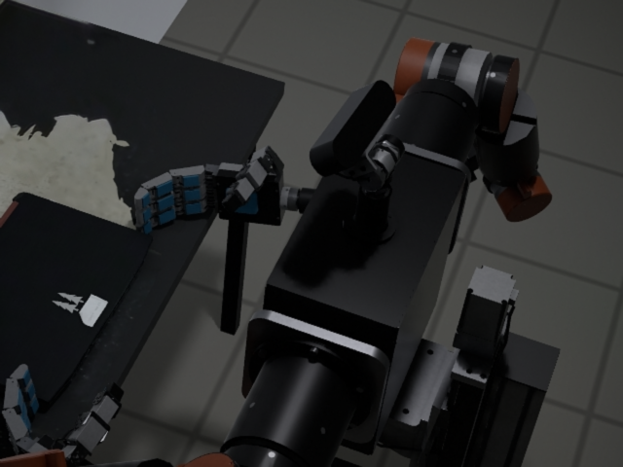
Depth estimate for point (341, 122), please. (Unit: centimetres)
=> Approximately 189 cm.
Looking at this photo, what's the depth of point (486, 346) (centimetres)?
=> Approximately 206 cm.
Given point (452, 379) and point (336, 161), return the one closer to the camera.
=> Point (336, 161).
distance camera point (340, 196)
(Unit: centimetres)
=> Approximately 206 cm.
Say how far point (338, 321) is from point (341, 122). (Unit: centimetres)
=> Approximately 25 cm.
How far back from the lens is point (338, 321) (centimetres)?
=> Approximately 194 cm.
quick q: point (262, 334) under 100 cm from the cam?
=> No.
